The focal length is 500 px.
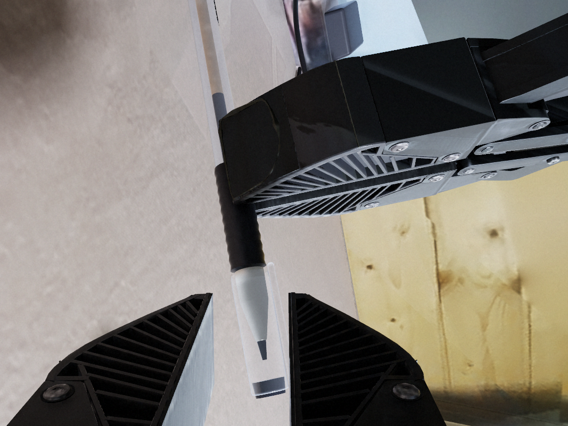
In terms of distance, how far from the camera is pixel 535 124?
13.3 cm

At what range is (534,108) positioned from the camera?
130 millimetres

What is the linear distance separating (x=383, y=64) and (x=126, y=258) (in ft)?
0.414

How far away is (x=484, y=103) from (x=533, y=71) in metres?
0.014

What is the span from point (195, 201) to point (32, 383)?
0.121 metres

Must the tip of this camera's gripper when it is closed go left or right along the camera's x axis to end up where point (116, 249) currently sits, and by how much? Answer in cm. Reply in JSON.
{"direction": "left", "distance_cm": 6.2}

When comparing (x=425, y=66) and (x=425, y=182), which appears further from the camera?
(x=425, y=182)

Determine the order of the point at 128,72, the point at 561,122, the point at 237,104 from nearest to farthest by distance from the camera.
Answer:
the point at 561,122 < the point at 128,72 < the point at 237,104

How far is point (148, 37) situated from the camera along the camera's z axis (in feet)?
0.735

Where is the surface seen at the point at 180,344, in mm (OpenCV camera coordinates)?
(-22, 27, 105)

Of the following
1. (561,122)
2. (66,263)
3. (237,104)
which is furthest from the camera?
(237,104)

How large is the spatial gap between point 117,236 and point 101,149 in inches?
1.32

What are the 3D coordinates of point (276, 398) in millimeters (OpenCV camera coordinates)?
(-5, 126, 341)

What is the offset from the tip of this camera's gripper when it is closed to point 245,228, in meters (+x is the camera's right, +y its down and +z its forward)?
(-0.008, -0.028, 0.008)

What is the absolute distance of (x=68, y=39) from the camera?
0.581 ft

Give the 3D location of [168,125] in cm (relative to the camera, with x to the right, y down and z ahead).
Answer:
(-5.4, -4.1, 23.5)

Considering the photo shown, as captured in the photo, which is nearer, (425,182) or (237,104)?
(425,182)

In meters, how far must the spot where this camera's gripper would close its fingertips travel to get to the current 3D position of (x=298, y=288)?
0.271

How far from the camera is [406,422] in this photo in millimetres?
78

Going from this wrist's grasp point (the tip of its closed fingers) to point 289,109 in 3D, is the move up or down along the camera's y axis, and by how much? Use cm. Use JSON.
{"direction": "up", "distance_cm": 6.0}

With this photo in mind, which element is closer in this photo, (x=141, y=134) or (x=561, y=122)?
(x=561, y=122)

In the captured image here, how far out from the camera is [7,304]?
0.481 feet

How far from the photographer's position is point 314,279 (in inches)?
17.64

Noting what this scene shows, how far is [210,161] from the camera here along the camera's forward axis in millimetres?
273

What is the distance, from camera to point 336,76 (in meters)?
0.129

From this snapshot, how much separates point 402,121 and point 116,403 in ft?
0.293

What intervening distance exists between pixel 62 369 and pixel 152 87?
157 mm
